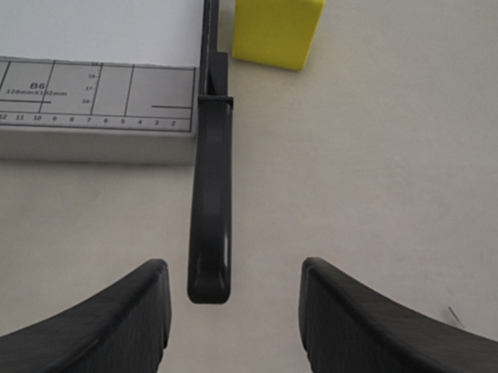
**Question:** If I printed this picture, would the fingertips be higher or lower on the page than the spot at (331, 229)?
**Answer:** lower

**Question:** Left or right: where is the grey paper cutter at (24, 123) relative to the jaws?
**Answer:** left

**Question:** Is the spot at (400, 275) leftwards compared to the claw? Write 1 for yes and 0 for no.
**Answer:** 0

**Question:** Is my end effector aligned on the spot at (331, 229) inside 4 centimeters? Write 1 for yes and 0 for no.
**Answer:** 0

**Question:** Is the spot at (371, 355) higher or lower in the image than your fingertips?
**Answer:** lower

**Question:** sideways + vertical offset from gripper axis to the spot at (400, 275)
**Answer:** 10.7 centimeters right / 4.8 centimeters down

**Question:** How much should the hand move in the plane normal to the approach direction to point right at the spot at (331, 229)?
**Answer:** 6.6 centimeters right / 2.3 centimeters down

